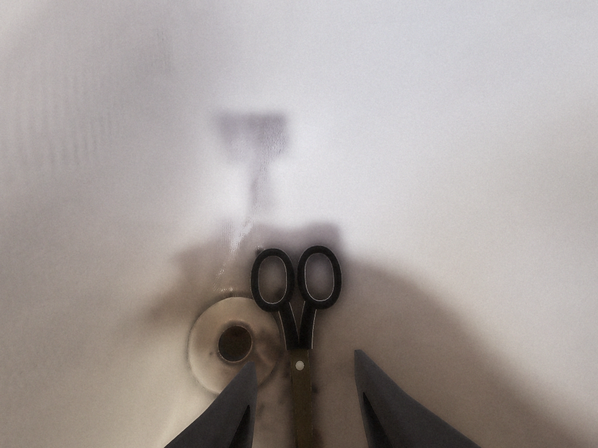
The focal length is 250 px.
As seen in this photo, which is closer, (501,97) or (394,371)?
(501,97)

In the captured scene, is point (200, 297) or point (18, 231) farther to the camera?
point (200, 297)

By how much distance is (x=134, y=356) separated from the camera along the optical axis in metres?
0.135

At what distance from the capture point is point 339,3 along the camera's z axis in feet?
0.447

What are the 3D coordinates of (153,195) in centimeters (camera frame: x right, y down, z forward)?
(-7.2, -1.4, 12.6)

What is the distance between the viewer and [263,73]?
15.8cm

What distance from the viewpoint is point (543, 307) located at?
137 mm

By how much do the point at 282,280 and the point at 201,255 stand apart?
58mm

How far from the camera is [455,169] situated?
0.160 metres

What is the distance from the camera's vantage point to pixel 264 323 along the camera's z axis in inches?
6.99

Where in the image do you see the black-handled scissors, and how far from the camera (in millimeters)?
[310, 308], 163 millimeters

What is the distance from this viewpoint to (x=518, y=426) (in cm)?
13.1

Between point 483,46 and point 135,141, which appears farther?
point 483,46

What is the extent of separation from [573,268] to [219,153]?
0.205 m

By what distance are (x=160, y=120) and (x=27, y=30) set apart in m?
0.054

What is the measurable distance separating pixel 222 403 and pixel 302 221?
0.414ft

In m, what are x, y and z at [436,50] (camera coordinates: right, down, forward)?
(0.075, -0.094, 0.138)

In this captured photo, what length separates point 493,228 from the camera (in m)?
0.152
